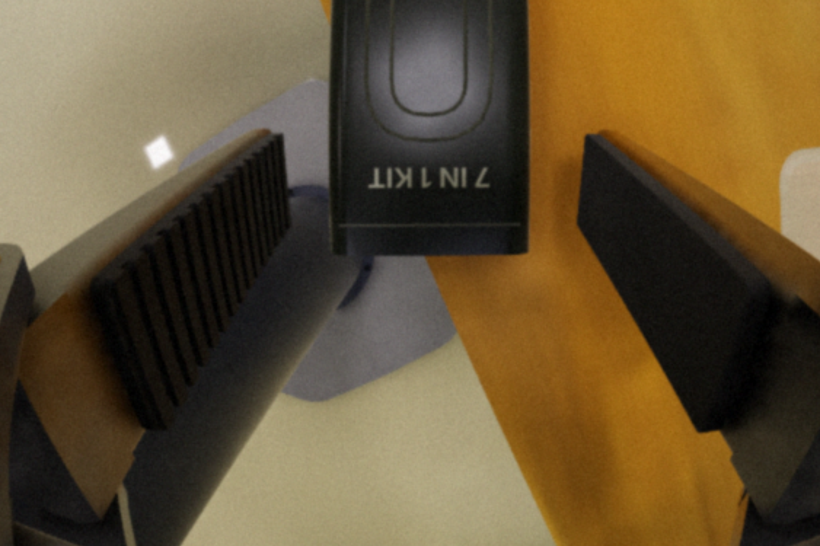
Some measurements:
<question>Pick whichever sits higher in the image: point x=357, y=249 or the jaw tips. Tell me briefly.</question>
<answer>The jaw tips are higher in the image.</answer>
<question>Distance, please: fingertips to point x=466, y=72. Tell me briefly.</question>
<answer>I estimate 2.2 cm.</answer>
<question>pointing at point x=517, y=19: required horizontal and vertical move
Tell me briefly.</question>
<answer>Correction is 1.9 cm to the right and 3.2 cm up.</answer>
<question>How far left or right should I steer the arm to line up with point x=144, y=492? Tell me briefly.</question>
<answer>Close to 12.6 cm to the left.</answer>
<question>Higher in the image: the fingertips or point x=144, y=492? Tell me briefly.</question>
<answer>In the image, the fingertips appear higher than point x=144, y=492.</answer>
